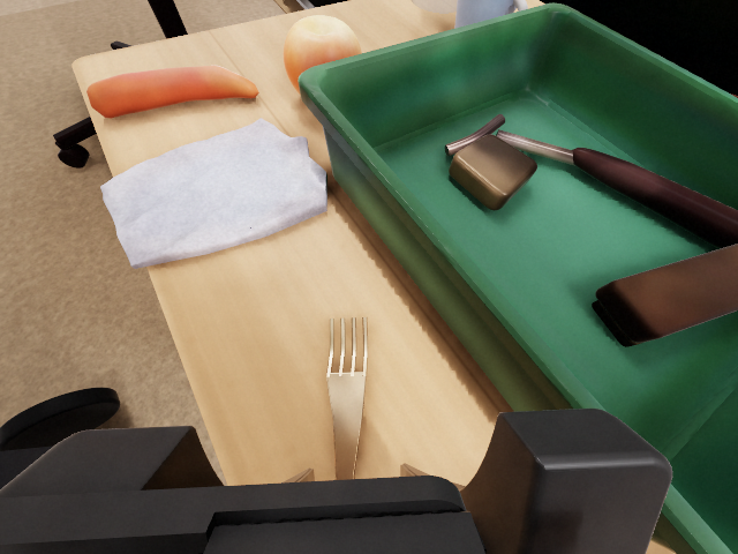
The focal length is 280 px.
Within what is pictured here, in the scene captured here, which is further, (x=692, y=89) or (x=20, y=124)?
(x=20, y=124)

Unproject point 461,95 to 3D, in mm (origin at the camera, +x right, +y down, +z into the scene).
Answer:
(87, -169, 263)

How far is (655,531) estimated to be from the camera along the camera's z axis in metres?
0.113

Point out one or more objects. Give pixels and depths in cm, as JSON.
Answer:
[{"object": "metal utensil", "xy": [353, 395], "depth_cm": 15.8}, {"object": "dark brown block", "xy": [646, 315], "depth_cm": 16.4}, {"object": "grey cloth", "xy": [225, 200], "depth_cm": 21.1}]

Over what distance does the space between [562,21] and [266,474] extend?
43.1 centimetres

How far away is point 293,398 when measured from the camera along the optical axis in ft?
0.529

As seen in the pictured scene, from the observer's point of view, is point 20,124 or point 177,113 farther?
point 20,124

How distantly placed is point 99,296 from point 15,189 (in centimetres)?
45.3

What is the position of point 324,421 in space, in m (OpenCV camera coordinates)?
(-0.025, 0.080, 0.157)

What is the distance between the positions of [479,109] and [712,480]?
30.7 centimetres

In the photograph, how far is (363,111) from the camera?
22.5 centimetres

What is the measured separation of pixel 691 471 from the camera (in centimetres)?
14.1

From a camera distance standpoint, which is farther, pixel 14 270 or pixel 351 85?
pixel 14 270

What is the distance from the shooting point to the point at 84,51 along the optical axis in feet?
3.458

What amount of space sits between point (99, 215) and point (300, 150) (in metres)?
0.821

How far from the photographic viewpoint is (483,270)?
201 millimetres

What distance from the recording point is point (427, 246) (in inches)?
5.79

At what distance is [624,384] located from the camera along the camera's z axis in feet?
0.562
